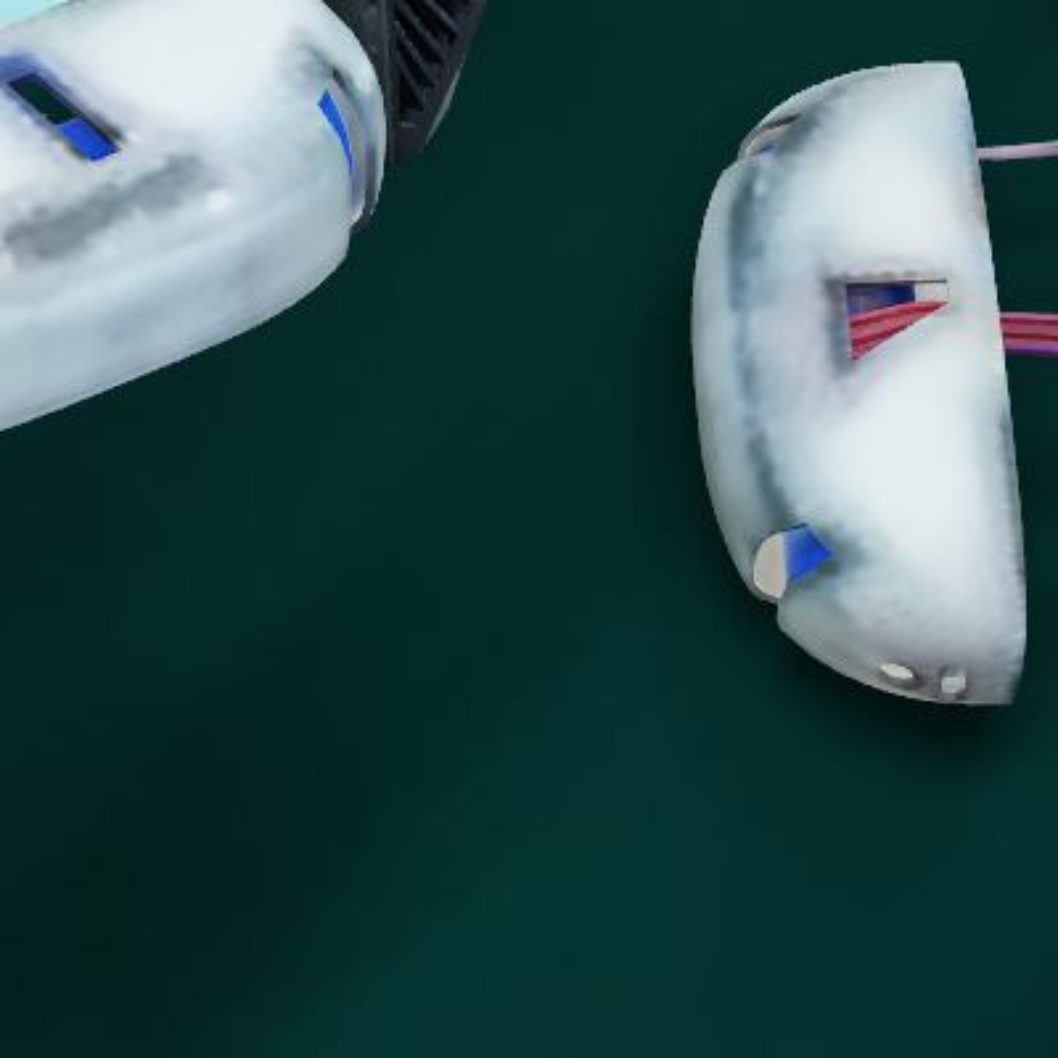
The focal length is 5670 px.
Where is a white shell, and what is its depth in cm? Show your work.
Pixel: (874, 514)
Edge pixels: (693, 366), (1007, 387)
Size in the image = sqrt((1007 - 693)^2 + (387 - 366)^2) = 315 px
Real size: about 4.3 cm
Depth = focal length * real size / size in the image = 5670 * 4.3 / 315 = 77.4 cm
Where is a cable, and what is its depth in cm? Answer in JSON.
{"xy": [911, 313], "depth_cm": 76.1}
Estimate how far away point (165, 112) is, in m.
0.605
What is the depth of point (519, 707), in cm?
74.6
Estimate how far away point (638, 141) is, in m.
0.800
